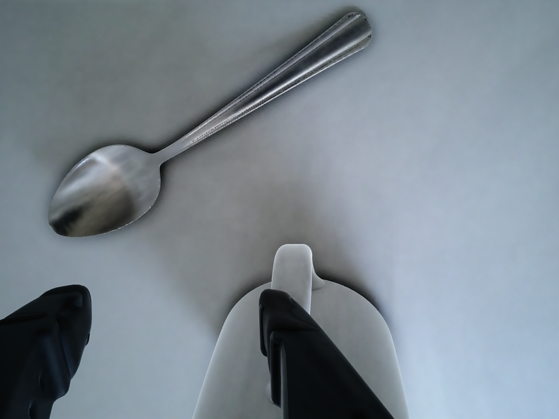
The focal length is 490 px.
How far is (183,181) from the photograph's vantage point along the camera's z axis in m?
0.204

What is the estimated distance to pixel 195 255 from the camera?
22.1cm

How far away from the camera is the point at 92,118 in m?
0.194

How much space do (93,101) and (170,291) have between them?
3.64 inches

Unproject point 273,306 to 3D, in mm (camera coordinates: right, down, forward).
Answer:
(-1, 16, 80)

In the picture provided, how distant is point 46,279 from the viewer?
9.28 inches

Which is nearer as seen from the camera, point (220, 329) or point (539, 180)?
point (539, 180)

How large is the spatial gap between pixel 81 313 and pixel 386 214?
0.466ft

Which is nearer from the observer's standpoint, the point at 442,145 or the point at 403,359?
the point at 442,145

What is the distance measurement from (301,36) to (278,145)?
42 mm

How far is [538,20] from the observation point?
0.163 m

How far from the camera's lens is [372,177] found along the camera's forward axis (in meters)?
0.195

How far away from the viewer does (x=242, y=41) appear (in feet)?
0.574

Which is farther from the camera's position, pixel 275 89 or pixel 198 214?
pixel 198 214

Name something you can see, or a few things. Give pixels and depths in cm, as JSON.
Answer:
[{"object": "silver spoon", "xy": [95, 185], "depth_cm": 20.2}]

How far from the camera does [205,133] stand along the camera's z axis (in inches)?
7.12

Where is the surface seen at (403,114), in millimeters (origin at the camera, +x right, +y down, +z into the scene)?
(46, -35, 182)

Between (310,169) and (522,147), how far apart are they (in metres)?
0.080
